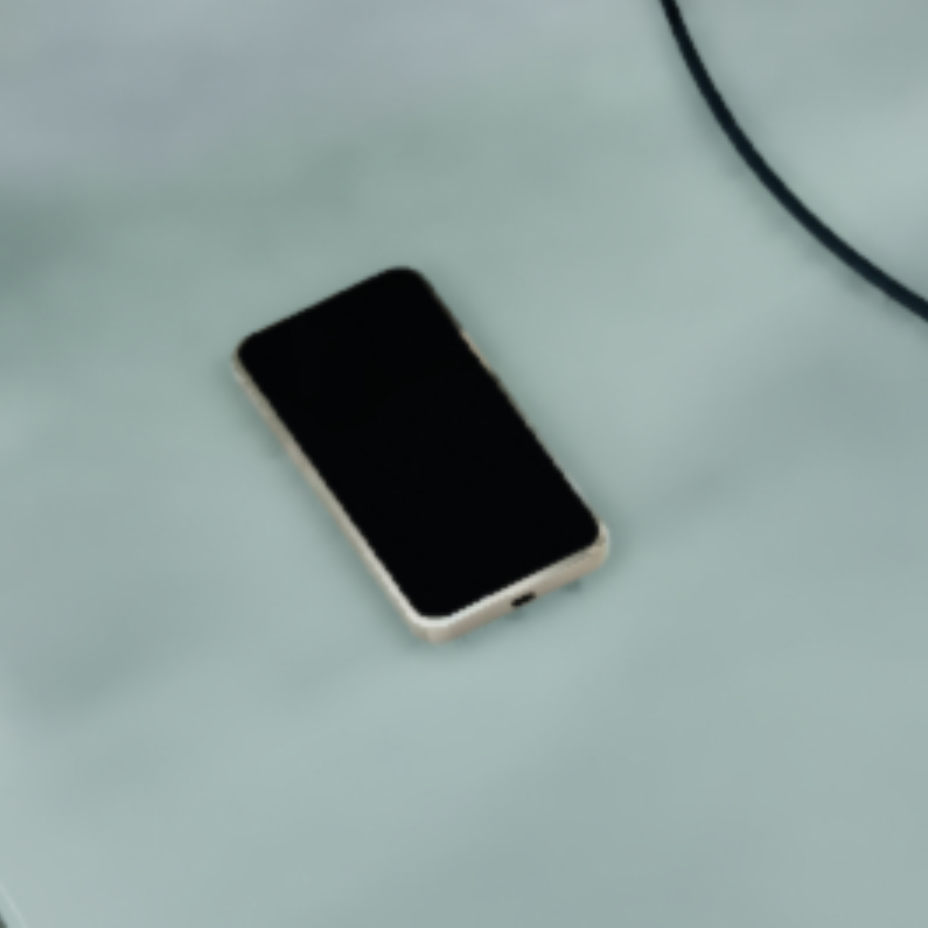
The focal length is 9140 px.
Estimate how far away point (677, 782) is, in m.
2.973
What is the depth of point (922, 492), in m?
3.048
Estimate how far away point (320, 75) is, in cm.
321.0
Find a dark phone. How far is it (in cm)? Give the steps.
Position in the image: (474, 495)
Edges: (333, 514), (507, 392)
Size in pixels = sqrt((507 - 333)^2 + (514 - 392)^2) = 213 px
Actual size: about 7.4 cm
Distance from the camera = focal length * actual size / size in pixels = 9140 * 7.4 / 213 = 317.5 cm
